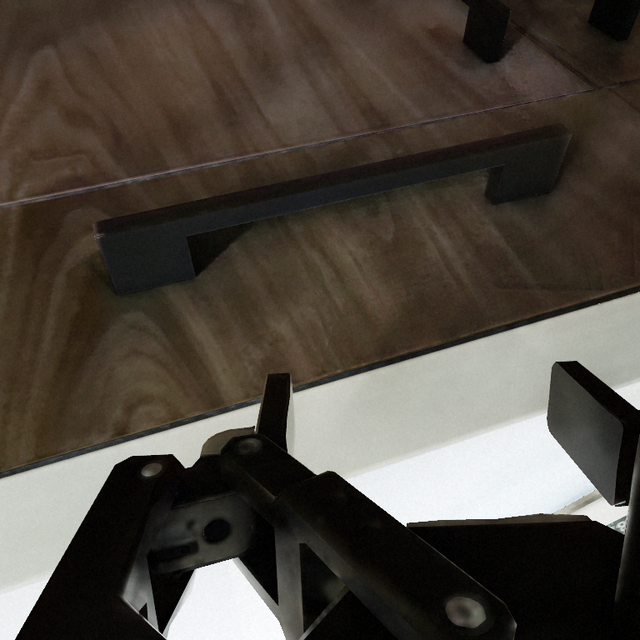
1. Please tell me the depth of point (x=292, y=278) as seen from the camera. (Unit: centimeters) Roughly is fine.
25 cm
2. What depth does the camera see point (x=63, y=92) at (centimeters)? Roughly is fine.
36 cm
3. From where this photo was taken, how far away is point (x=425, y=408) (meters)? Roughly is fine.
0.21 m
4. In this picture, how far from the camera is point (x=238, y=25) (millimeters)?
425 mm
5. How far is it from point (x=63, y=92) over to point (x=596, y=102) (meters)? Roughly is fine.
0.33 m
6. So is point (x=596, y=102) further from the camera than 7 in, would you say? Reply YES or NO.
YES
